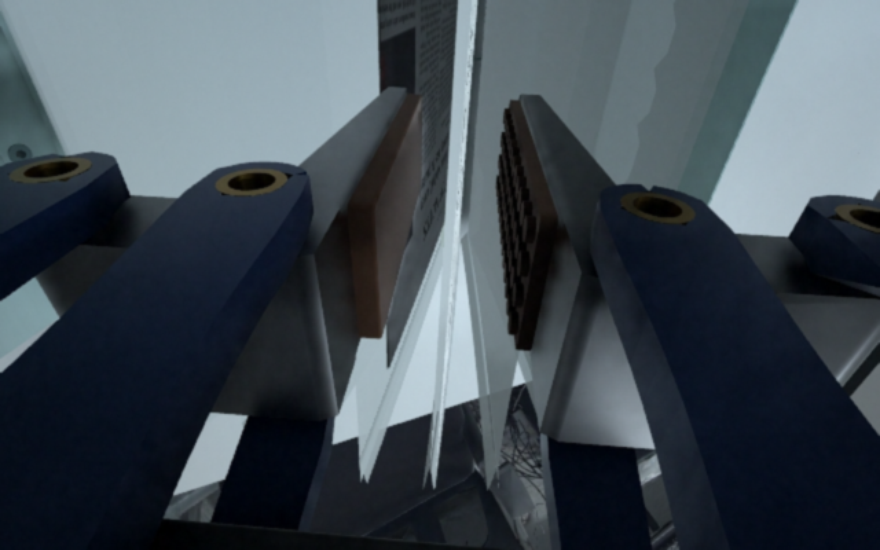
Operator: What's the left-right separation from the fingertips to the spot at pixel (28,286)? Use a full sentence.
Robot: Compared with the fingertips, the spot at pixel (28,286) sits off to the side by 25.3 centimeters to the left.
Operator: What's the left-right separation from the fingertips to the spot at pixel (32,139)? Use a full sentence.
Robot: Compared with the fingertips, the spot at pixel (32,139) sits off to the side by 24.2 centimeters to the left.
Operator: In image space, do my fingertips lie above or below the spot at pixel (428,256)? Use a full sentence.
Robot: The fingertips appear above the spot at pixel (428,256) in the picture.
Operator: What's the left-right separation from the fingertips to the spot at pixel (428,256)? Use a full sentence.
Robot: Compared with the fingertips, the spot at pixel (428,256) sits off to the side by 2.2 centimeters to the left.
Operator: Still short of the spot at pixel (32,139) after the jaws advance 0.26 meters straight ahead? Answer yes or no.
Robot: No
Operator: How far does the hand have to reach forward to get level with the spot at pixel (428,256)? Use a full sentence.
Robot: The approach-axis offset between the TCP and the spot at pixel (428,256) is 14.3 centimeters.
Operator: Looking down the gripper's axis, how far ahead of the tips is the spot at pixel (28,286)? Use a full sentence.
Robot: Moving straight along its axis, the tool tip reaches the level of the spot at pixel (28,286) after 9.8 centimeters.
